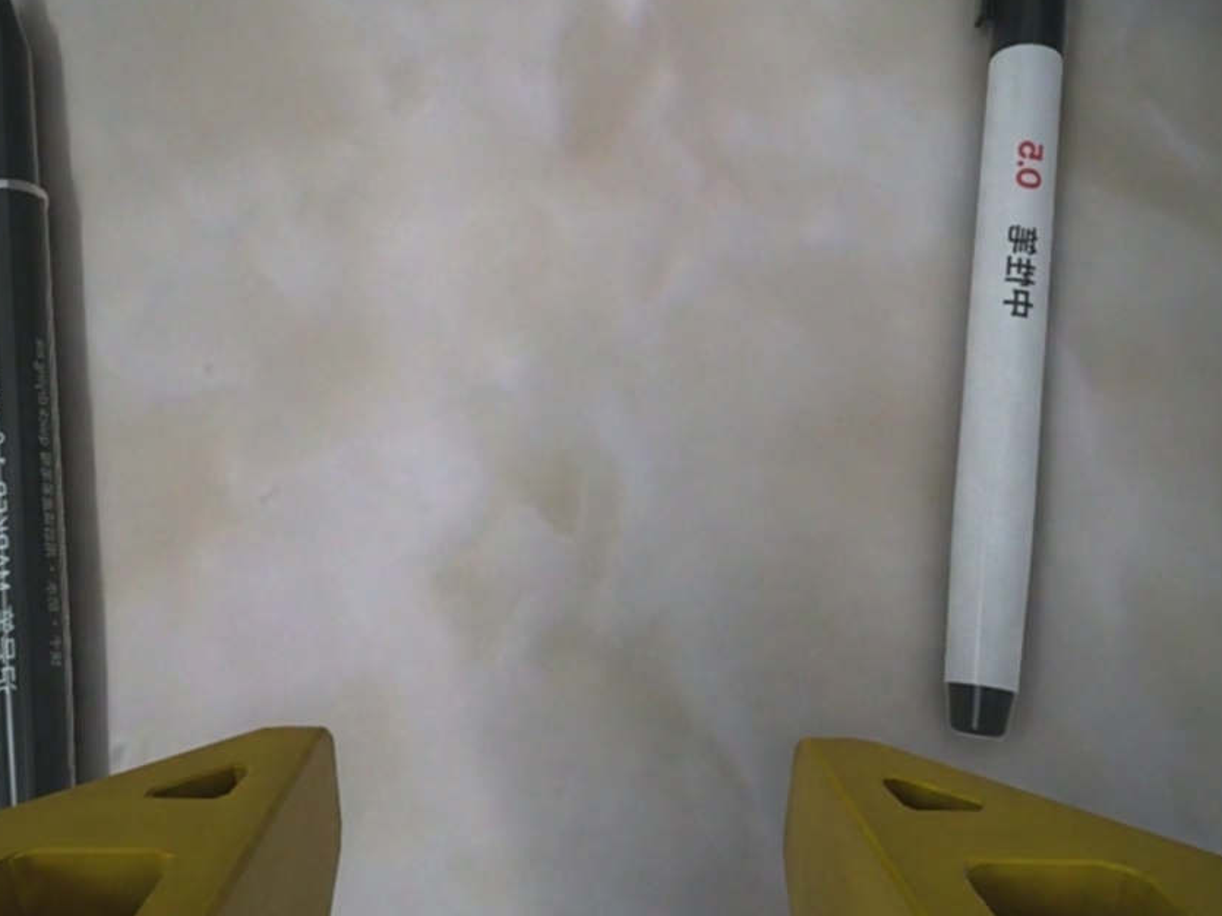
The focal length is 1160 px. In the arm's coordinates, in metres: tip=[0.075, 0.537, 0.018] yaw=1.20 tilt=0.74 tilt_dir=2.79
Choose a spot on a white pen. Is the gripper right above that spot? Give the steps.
White pen: pixel (994, 471)
Where the gripper would land: (566, 761)
Error right in the picture: about 0.055 m
Error up in the picture: about 0.038 m
Picture right, in the arm's axes = (cos(yaw), sin(yaw)) = (cos(1.20), sin(1.20)) = (0.362, 0.932)
Picture up, in the arm's axes = (-sin(yaw), cos(yaw)) = (-0.932, 0.362)
Move = error right * picture right + error up * picture up = 0.055 * (0.362, 0.932) + 0.038 * (-0.932, 0.362) = (-0.016, 0.065) m
Target = tip + move = (0.075, 0.537) + (-0.016, 0.065) = (0.059, 0.602) m
Length of the move = sqrt((-0.016)^2 + 0.065^2) = 0.067 m
Lined up (within 0.02 m)? 0.067 >= 0.02, so no
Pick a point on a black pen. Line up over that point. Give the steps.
Black pen: pixel (13, 372)
Where the gripper would land: (566, 761)
Error right in the picture: about -0.075 m
Error up in the picture: about 0.049 m
Picture right, in the arm's axes = (cos(yaw), sin(yaw)) = (cos(1.20), sin(1.20)) = (0.362, 0.932)
Picture up, in the arm's axes = (-sin(yaw), cos(yaw)) = (-0.932, 0.362)
Move = error right * picture right + error up * picture up = -0.075 * (0.362, 0.932) + 0.049 * (-0.932, 0.362) = (-0.073, -0.052) m
Target = tip + move = (0.075, 0.537) + (-0.073, -0.052) = (0.002, 0.485) m
Length of the move = sqrt((-0.073)^2 + (-0.052)^2) = 0.090 m
Lined up already (within 0.02 m)? 0.090 >= 0.02, so no
